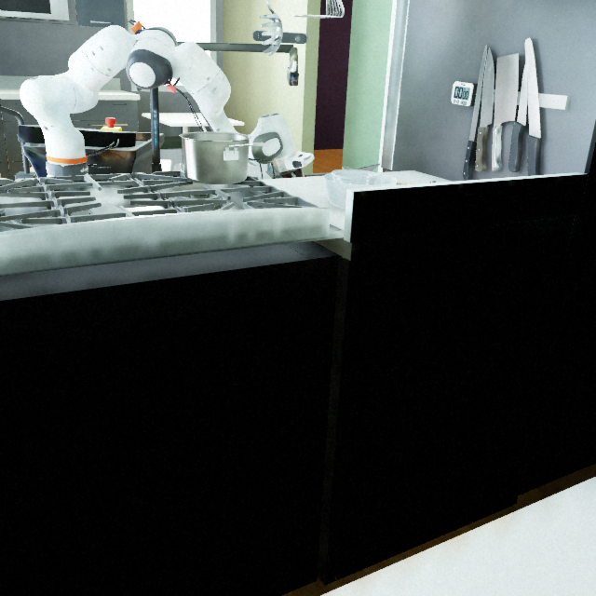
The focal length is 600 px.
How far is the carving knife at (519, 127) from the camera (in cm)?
150.3
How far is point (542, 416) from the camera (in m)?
1.778
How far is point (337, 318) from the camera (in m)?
1.270
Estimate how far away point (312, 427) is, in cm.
133.8
